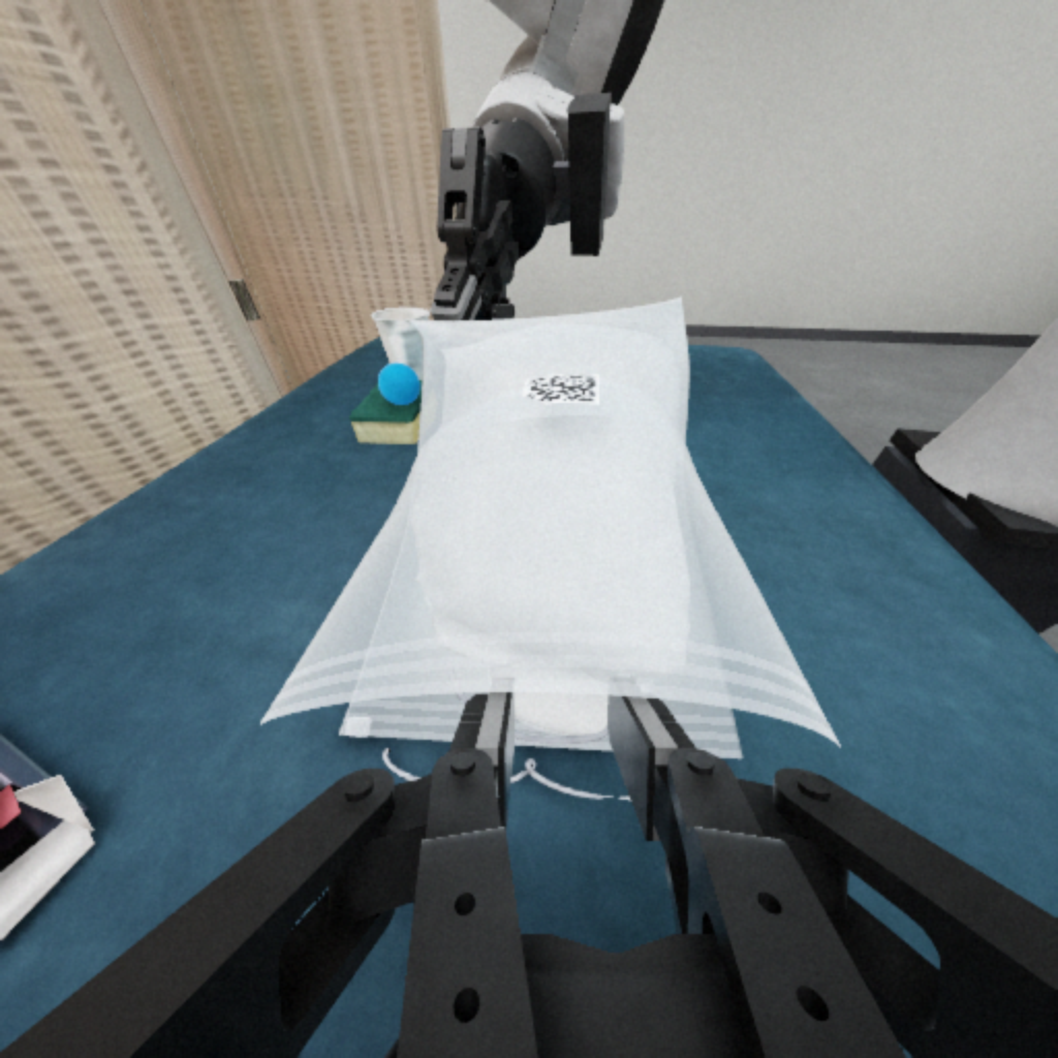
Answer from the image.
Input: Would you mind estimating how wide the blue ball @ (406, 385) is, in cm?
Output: 4.2 cm
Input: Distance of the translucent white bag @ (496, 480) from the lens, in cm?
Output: 15.3 cm
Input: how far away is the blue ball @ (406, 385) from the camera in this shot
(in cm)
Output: 39.6 cm
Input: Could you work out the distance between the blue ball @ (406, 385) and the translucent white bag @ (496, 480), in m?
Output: 0.303 m
